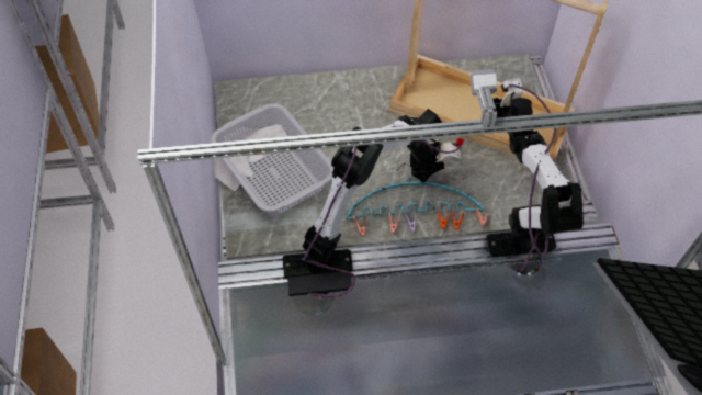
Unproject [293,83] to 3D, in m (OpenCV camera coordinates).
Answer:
(-0.198, -0.390, 2.683)

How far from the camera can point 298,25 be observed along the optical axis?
2534 mm

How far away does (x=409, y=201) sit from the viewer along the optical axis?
95.30 inches

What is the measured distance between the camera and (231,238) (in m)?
2.34

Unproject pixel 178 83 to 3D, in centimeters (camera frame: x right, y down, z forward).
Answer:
(-41.2, -27.1, 186.1)

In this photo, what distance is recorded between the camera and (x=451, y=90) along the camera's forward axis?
2667mm

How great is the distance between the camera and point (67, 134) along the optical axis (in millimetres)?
2877

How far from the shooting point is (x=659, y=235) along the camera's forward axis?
209.0cm

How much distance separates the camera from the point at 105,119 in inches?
136.51

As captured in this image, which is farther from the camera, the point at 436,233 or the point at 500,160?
the point at 500,160

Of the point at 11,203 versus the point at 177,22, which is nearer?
the point at 177,22

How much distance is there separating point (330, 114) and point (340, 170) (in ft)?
1.99

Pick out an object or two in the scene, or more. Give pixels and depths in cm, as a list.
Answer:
- plastic basket (252, 193): 230.1 cm
- blue hanger (483, 219): 235.8 cm

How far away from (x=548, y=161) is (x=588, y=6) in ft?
1.45

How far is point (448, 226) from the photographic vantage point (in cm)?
237.1

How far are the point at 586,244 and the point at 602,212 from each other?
0.524 feet

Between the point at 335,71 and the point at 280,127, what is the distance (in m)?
0.34

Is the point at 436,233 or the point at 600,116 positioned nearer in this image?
the point at 600,116
